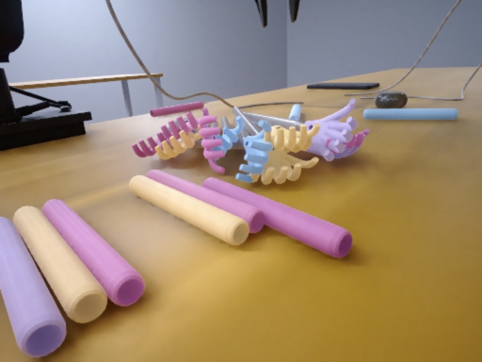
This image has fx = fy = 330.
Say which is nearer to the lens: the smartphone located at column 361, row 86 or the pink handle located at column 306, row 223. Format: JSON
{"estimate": "pink handle"}

